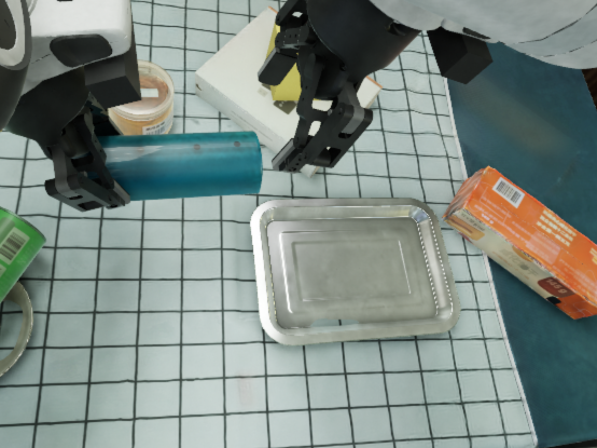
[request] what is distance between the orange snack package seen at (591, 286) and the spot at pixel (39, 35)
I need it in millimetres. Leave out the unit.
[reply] 675
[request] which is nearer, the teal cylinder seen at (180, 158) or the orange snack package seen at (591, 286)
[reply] teal cylinder
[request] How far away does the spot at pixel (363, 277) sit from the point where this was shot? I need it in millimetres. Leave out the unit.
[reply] 682
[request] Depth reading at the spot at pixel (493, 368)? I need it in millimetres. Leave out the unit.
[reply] 672
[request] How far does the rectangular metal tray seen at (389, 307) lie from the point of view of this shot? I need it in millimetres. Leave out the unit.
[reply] 673
